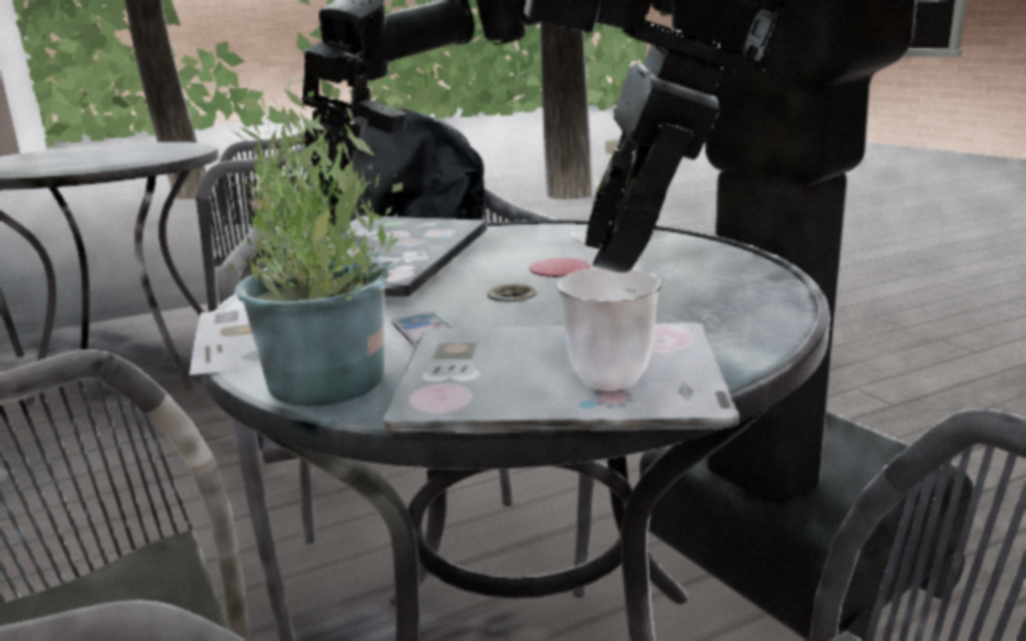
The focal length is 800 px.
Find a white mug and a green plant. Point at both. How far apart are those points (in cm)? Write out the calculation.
White mug: at (592, 322), depth ~ 68.8 cm
Green plant: at (305, 348), depth ~ 74.6 cm
Gap across the image ~ 26.2 cm
Depth gap = 74.6 - 68.8 = 5.8 cm
Straight-line distance = sqrt(gap across the image**2 + depth gap**2) = sqrt(26.2**2 + 5.8**2) = 26.8 cm
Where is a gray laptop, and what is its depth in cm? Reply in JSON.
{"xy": [518, 361], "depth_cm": 79.6}
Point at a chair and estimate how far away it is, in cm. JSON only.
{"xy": [178, 576], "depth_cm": 102.0}
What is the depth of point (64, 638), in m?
0.502
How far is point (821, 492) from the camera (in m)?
1.440
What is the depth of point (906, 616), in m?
0.815
